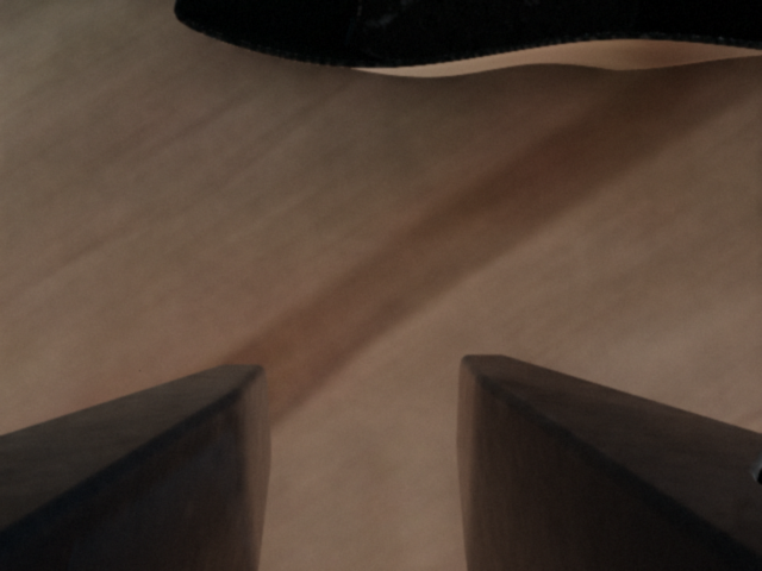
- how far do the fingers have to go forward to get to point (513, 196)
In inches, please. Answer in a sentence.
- Along the gripper's pointing direction, point (513, 196) lies ahead of the fingertips by 2.6 in.
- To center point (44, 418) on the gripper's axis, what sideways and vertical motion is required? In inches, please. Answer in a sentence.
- The sideways and vertical offset from the gripper's axis to point (44, 418) is 2.1 in to the left and 1.3 in down.
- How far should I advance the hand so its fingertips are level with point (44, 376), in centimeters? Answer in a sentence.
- Along where the gripper points, the separation between its tips and point (44, 376) is 5.4 cm.
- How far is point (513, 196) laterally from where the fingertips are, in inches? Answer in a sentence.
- The horizontal offset in the image from the tool tip to point (513, 196) is 0.9 in to the right.
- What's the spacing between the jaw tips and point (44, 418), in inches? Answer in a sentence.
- Measured at the fingertips, my distance to point (44, 418) is 3.2 in.
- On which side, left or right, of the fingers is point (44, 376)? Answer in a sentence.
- Compared with the jaws, point (44, 376) is off to the left.
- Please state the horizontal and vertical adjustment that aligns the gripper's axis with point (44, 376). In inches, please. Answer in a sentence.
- The in-plane displacement from the gripper axis to point (44, 376) amounts to 2.1 in to the left and 1.1 in down.
